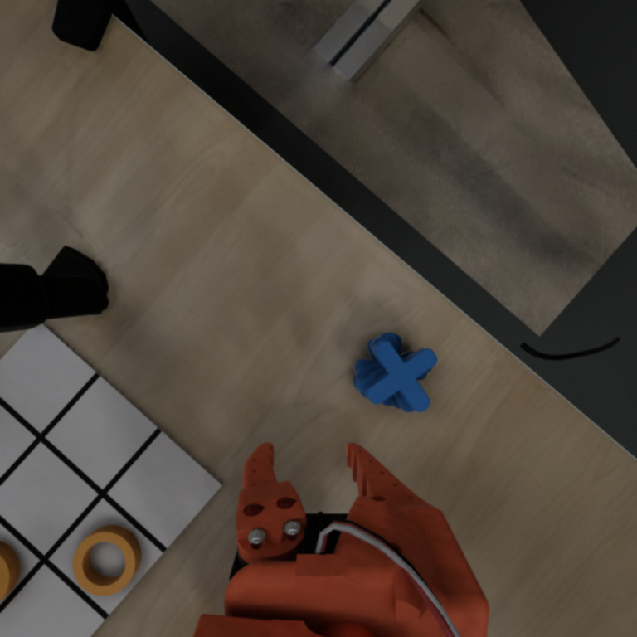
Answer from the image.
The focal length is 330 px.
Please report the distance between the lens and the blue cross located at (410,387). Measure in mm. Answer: 199 millimetres
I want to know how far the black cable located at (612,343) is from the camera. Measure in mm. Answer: 339 millimetres
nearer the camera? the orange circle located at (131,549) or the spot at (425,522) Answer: the spot at (425,522)
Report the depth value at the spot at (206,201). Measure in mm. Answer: 247 millimetres
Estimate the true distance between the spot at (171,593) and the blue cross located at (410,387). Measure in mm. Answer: 222 millimetres
